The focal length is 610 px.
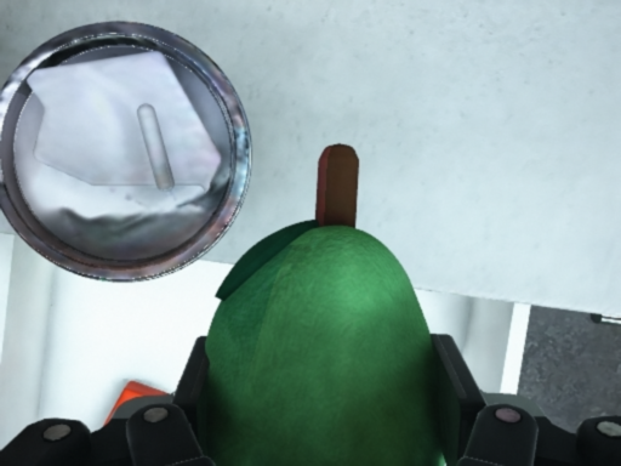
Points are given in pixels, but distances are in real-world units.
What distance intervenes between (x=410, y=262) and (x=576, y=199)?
0.113m

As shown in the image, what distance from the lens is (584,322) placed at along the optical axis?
1.304 m

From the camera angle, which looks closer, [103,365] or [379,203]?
[379,203]

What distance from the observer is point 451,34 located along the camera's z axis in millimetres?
375

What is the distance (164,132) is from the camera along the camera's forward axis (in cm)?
20.7

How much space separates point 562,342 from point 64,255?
1279 millimetres

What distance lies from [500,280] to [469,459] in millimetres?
298

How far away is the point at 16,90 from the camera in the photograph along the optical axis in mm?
202

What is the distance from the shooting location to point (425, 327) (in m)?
0.163

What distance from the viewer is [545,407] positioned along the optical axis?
1.313 meters

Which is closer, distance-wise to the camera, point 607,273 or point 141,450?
point 141,450

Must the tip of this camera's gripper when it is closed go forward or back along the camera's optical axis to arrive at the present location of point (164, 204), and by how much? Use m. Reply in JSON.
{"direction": "forward", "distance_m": 0.039}

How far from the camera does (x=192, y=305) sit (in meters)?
0.537

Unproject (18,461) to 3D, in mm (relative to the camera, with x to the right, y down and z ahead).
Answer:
(-52, 41, 111)

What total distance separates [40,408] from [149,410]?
0.471m

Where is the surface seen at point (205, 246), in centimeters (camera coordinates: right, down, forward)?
(-3.6, 0.5, 20.9)

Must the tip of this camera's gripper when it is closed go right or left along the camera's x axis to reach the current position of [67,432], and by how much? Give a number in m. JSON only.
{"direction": "left", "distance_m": 0.051}

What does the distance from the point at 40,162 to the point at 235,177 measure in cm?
6.5

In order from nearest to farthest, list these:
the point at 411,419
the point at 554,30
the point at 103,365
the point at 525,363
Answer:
the point at 411,419, the point at 554,30, the point at 103,365, the point at 525,363

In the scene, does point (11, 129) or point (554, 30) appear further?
point (554, 30)

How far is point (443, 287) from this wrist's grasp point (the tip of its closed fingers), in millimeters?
225

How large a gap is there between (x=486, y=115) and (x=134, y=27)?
24.4 cm

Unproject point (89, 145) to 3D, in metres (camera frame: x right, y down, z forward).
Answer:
(-0.074, -0.029, 0.205)

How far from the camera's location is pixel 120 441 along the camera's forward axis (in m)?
0.125

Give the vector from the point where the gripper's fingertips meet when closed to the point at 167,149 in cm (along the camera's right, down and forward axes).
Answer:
(-5.2, -6.4, 3.1)

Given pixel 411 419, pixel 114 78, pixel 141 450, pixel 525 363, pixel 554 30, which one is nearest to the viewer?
pixel 141 450

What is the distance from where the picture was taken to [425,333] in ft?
0.529
